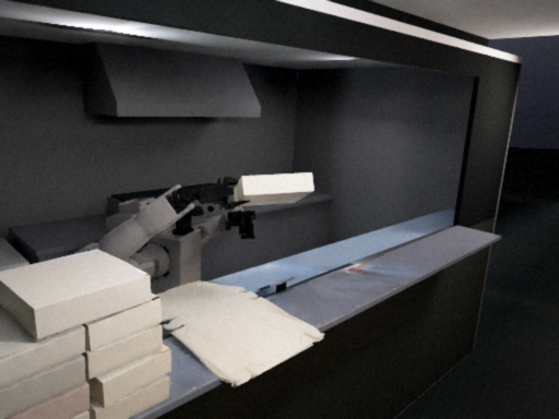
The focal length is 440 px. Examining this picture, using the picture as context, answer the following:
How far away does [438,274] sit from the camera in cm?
255.1

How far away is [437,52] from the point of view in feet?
6.657

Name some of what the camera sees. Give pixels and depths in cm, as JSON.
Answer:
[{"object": "small box", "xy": [116, 356], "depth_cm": 94.0}, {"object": "large box", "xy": [50, 312], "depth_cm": 82.2}]

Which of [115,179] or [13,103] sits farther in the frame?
[115,179]

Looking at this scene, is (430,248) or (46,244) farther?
(46,244)

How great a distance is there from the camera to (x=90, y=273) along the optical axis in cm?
96.5

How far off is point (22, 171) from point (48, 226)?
366mm

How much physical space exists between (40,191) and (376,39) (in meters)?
2.246

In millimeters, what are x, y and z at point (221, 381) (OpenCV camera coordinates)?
(-150, 442, 1125)

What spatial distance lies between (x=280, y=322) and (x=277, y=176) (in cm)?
46.7

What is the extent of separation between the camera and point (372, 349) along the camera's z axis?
7.153 feet

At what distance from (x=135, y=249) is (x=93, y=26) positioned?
3.858ft

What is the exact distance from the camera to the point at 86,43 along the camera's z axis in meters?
2.679

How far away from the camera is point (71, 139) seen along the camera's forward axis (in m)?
2.844

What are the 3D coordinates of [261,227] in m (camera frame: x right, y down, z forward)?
(-0.144, 0.144, 3.499)

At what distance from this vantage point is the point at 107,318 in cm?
91.4

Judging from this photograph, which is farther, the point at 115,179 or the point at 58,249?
the point at 115,179

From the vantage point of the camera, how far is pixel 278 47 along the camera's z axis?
8.154ft
